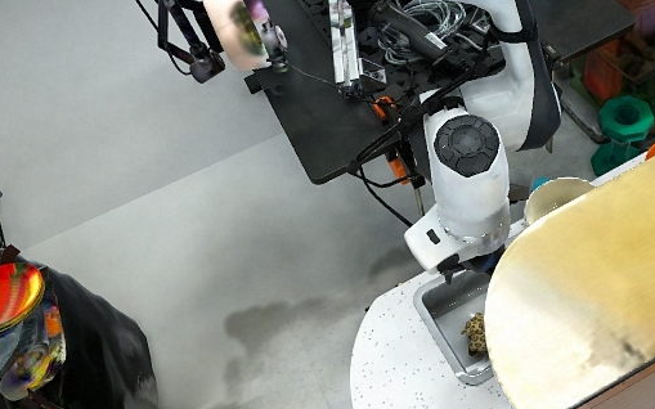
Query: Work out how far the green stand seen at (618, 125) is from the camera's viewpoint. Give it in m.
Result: That's 1.56 meters.
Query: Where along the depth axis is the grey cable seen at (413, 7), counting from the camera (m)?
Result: I'd estimate 1.10 meters.
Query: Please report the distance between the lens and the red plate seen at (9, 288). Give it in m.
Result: 1.14 meters or so.
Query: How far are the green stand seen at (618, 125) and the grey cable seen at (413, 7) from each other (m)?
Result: About 0.75 meters apart.
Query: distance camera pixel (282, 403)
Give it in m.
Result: Depth: 1.62 meters.
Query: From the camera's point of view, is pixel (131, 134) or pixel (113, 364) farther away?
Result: Pixel (131, 134) is the more distant one.
